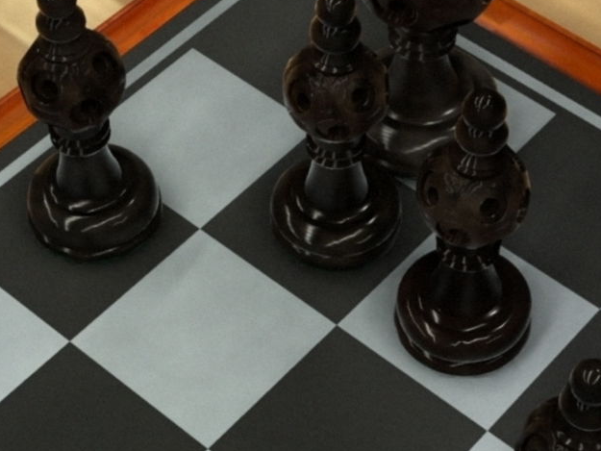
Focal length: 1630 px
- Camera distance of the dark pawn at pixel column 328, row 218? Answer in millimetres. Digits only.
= 344
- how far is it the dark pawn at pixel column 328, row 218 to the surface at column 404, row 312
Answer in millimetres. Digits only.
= 27
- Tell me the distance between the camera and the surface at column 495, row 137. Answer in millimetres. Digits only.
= 290
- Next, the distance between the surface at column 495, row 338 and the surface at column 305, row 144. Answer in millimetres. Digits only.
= 72
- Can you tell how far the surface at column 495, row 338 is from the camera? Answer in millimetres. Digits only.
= 327
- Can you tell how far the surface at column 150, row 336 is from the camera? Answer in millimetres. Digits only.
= 340
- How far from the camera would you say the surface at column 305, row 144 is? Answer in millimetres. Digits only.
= 373
